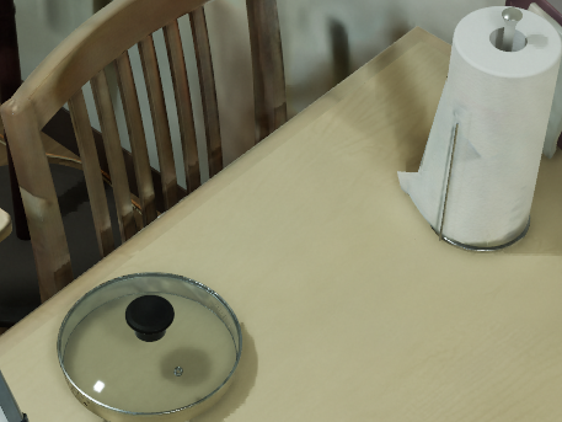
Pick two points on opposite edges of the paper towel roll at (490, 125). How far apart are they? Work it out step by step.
True size ~ 13.3 cm
Edge pixels: (435, 114), (544, 136)
Size in pixels = sqrt((544 - 435)**2 + (136 - 114)**2) = 111 px
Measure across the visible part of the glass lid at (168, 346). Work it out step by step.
True size ~ 20.6 cm
Edge pixels: (56, 346), (241, 346)
Size in pixels = 241 - 56 = 185 px
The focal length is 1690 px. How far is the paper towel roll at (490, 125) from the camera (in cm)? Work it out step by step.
Distance from the camera = focal length * true size / size in pixels = 1690 * 13.3 / 111 = 202.5 cm
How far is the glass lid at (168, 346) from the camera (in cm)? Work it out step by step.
Distance from the camera = focal length * true size / size in pixels = 1690 * 20.6 / 185 = 188.2 cm
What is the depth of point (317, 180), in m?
2.126
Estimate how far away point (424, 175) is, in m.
2.063
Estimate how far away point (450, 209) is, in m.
2.020
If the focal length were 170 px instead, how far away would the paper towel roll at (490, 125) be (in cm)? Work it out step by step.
Distance from the camera = focal length * true size / size in pixels = 170 * 13.3 / 111 = 20.4 cm
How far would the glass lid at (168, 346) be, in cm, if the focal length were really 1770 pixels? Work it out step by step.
Distance from the camera = focal length * true size / size in pixels = 1770 * 20.6 / 185 = 197.1 cm
